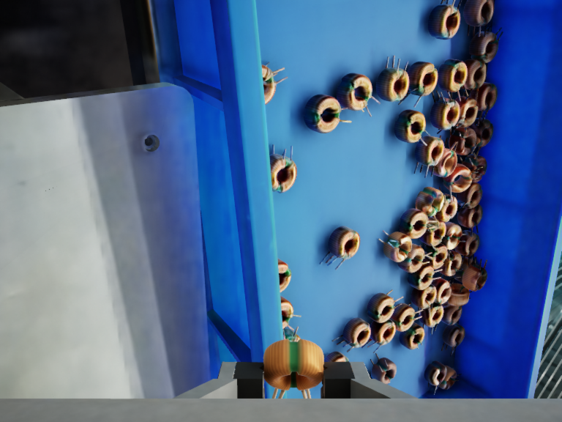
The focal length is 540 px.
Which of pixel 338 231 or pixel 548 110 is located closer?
pixel 338 231

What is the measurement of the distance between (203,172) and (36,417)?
0.170m

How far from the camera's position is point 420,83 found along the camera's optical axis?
1.169ft

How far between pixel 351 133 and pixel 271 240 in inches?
5.56

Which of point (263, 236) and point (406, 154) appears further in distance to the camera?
point (406, 154)

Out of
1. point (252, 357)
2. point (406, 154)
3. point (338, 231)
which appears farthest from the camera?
point (406, 154)

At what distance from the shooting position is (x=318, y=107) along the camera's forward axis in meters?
0.311

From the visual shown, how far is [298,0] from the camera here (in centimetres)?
29.3

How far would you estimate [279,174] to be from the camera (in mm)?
321

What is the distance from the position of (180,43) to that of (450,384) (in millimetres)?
420

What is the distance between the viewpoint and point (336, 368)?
17.9 centimetres

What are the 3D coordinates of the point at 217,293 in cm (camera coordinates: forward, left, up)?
(31.5, 3.7, -4.8)

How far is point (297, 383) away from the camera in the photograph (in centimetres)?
18.6

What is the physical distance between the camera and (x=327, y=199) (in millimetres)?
357

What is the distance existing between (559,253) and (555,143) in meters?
0.091

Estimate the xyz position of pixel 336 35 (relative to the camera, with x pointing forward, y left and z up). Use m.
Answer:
(0.317, -0.033, 0.102)

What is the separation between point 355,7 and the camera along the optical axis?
319 mm
